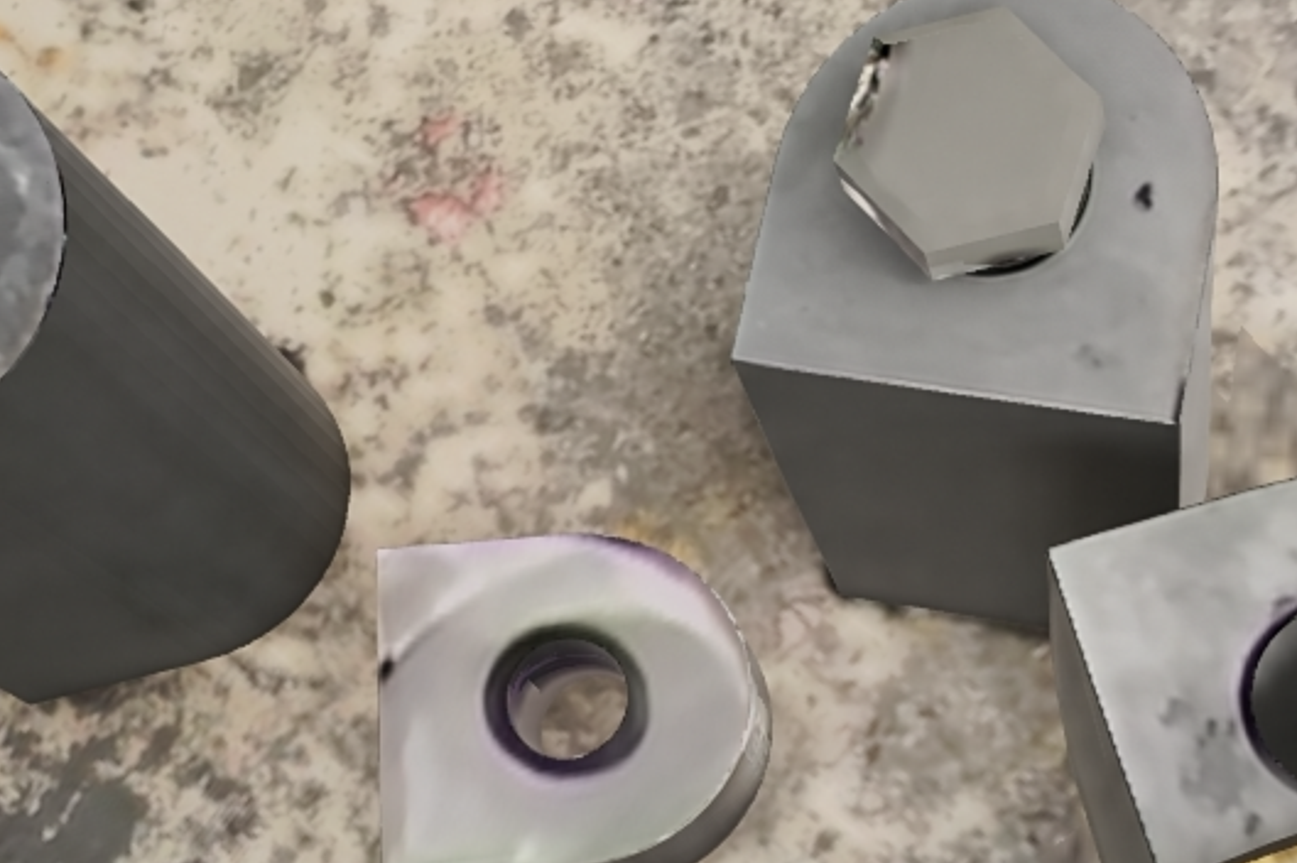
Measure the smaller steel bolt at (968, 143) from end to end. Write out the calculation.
True span: about 8.4 cm
Edge pixels: (926, 271), (1012, 14)
Span in the image = sqrt((1012 - 926)^2 + (271 - 14)^2) = 271 px
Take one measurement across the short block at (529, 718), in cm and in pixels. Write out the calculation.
True span: about 14.9 cm
Edge pixels: (377, 730), (769, 700)
Span in the image = sqrt((769 - 377)^2 + (730 - 700)^2) = 393 px
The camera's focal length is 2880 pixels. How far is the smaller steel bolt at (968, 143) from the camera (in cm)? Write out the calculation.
Distance = focal length * true span / span in the image = 2880 * 8.4 / 271 = 89.3 cm
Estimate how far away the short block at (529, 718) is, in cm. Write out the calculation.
Distance = focal length * true span / span in the image = 2880 * 14.9 / 393 = 109.2 cm
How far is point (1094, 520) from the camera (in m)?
0.991
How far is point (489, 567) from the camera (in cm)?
111.2
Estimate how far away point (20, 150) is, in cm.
90.5
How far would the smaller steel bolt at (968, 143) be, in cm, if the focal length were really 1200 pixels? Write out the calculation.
Distance = focal length * true span / span in the image = 1200 * 8.4 / 271 = 37.2 cm
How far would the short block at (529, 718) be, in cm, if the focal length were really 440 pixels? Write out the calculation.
Distance = focal length * true span / span in the image = 440 * 14.9 / 393 = 16.7 cm
